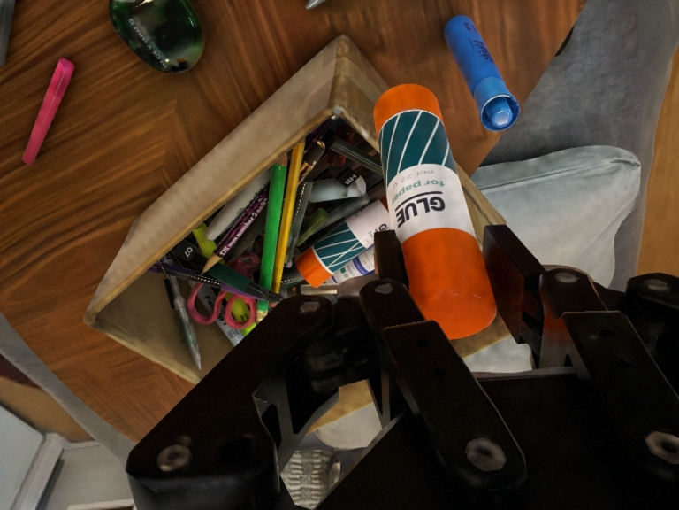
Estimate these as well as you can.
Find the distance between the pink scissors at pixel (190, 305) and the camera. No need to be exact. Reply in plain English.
That's 40 cm.
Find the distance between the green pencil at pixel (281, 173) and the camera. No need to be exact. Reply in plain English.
That's 31 cm.
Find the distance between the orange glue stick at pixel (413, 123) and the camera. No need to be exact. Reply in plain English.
That's 19 cm.
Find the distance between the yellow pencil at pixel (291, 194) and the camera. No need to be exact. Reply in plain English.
That's 32 cm.
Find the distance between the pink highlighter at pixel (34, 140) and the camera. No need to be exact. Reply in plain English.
That's 36 cm.
